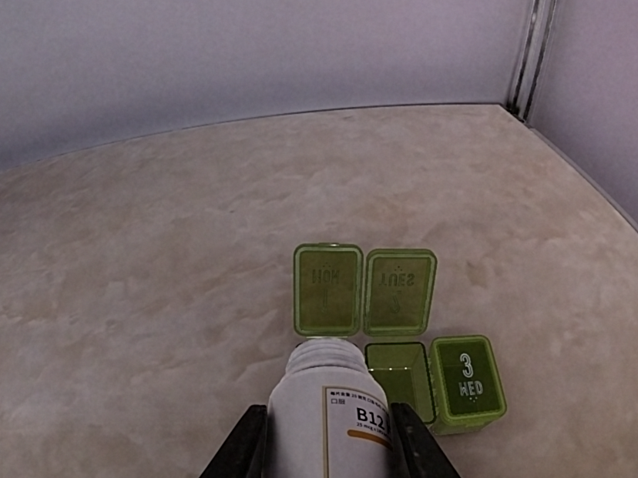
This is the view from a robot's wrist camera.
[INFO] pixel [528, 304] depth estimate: 201 mm
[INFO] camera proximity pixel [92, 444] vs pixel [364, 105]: pixel [92, 444]
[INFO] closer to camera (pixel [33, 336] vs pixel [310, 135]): pixel [33, 336]
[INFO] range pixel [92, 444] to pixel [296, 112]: 374 mm
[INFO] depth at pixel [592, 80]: 339 mm
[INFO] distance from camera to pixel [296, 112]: 418 mm
